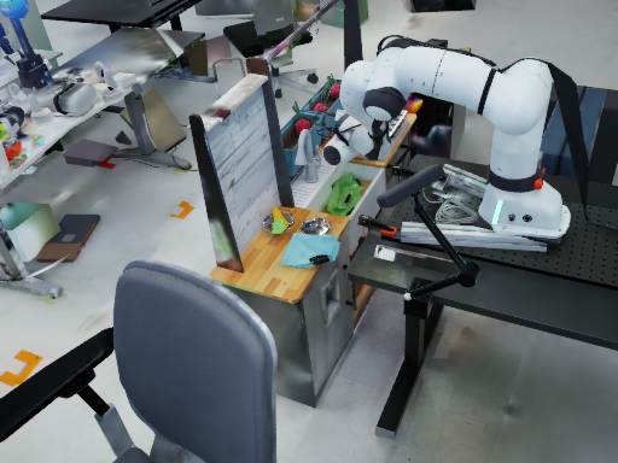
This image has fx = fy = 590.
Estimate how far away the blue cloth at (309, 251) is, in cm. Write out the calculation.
True span ≈ 15.6 cm
Endpoints: (286, 250), (337, 253)
Apparent span = √((337 − 286)² + (253 − 250)²) = 51 px
Distance from the camera = focal length × true span ÷ apparent span = 590 × 15.6 ÷ 51 = 180.5 cm
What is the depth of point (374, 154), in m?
1.845
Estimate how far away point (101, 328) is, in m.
2.419
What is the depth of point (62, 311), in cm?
251.8
